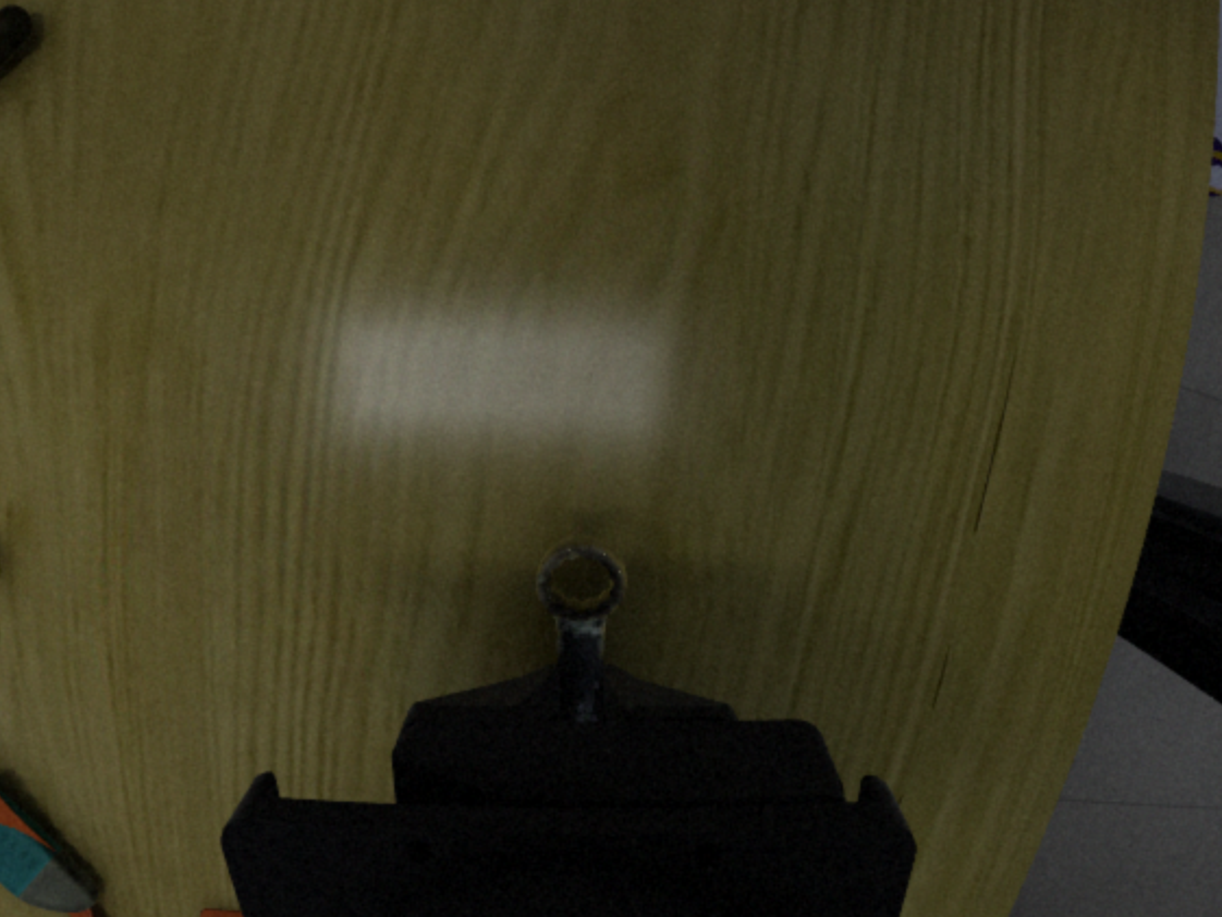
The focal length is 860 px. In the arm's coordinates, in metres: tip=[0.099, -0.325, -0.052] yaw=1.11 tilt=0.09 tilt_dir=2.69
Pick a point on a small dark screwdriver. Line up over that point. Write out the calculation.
Small dark screwdriver: pixel (11, 20)
Going straight down, the gripper lands at: (584, 656)
Error right in the image ≈ -0.169 m
Error up in the image ≈ 0.197 m
Image right, in the arm's axes = (cos(yaw), sin(yaw)) = (cos(1.11), sin(1.11)) = (0.445, 0.896)
Image up, in the arm's axes = (-sin(yaw), cos(yaw)) = (-0.896, 0.445)
Move = error right * image right + error up * image up = -0.169 * (0.445, 0.896) + 0.197 * (-0.896, 0.445) = (-0.252, -0.064) m
Goal = tip + move = (0.099, -0.325) + (-0.252, -0.064) = (-0.153, -0.389) m
Distance to move = sqrt((-0.252)^2 + (-0.064)^2) = 0.260 m
Already lined up (within 0.02 m)? 0.260 >= 0.02, so no
